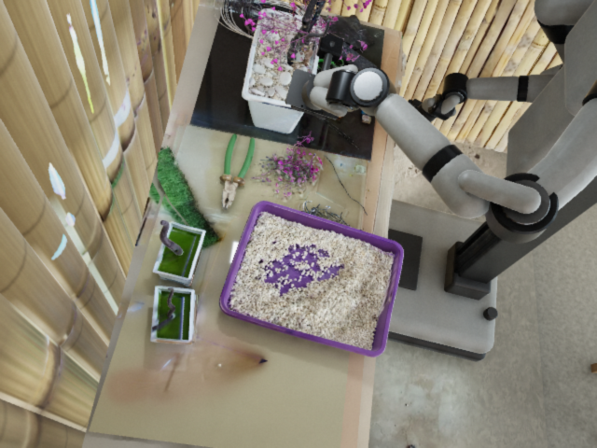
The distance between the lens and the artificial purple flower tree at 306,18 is 1.03 m.
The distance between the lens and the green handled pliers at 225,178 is 1.16 m.
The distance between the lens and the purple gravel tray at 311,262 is 1.12 m.
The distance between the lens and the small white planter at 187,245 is 1.06 m.
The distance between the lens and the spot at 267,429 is 0.98 m.
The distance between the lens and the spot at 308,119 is 1.27 m.
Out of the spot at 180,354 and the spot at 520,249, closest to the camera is the spot at 180,354.
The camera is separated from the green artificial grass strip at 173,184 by 1.16 m.
